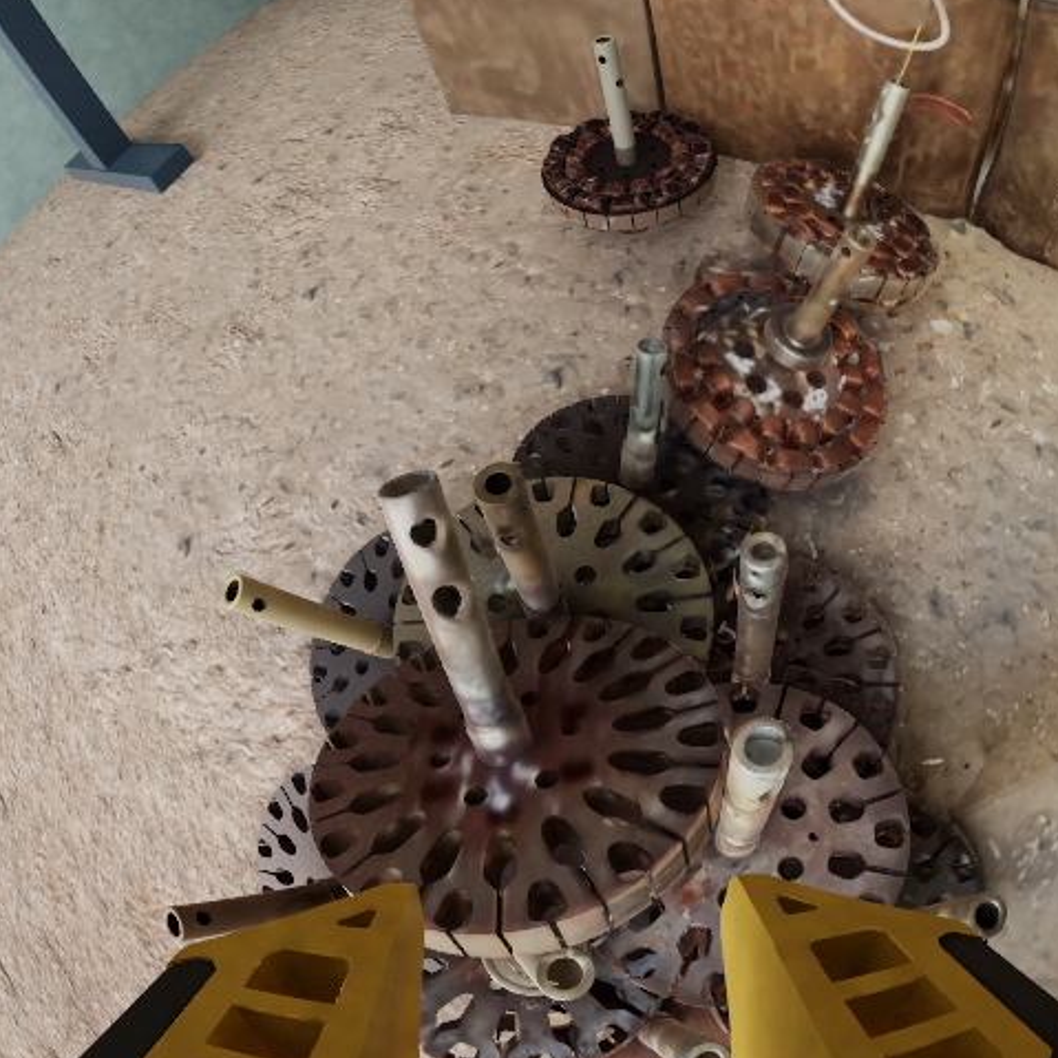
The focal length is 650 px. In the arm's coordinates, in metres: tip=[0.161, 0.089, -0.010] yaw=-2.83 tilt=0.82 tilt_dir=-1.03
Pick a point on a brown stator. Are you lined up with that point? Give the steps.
Brown stator: pixel (498, 771)
Going straight down, the gripper lands at: (633, 851)
Gap right in the picture ≈ -0.043 m
Gap up in the picture ≈ 0.024 m
Picture right, in the arm's axes = (cos(yaw), sin(yaw)) = (cos(-2.83), sin(-2.83)) = (-0.952, -0.307)
Picture up, in the arm's axes = (-sin(yaw), cos(yaw)) = (0.307, -0.952)
Move = gap right × picture right + gap up × picture up = -0.043 × (-0.952, -0.307) + 0.024 × (0.307, -0.952) = (0.048, -0.010) m
Goal = tip + move = (0.161, 0.089) + (0.048, -0.010) = (0.209, 0.079) m
Length of the move = √(0.048² + (-0.010)²) = 0.049 m
Lined up (within 0.02 m)? 0.049 ≥ 0.02, so no
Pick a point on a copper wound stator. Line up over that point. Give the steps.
Copper wound stator: pixel (800, 217)
Going straight down, the gripper lands at: (633, 851)
Gap right in the picture ≈ 0.116 m
Gap up in the picture ≈ 0.317 m
Picture right, in the arm's axes = (cos(yaw), sin(yaw)) = (cos(-2.83), sin(-2.83)) = (-0.952, -0.307)
Picture up, in the arm's axes = (-sin(yaw), cos(yaw)) = (0.307, -0.952)
Move = gap right × picture right + gap up × picture up = 0.116 × (-0.952, -0.307) + 0.317 × (0.307, -0.952) = (-0.013, -0.337) m
Goal = tip + move = (0.161, 0.089) + (-0.013, -0.337) = (0.148, -0.248) m
Length of the move = √((-0.013)² + (-0.337)²) = 0.337 m
Lined up already (within 0.02 m)? 0.337 ≥ 0.02, so no
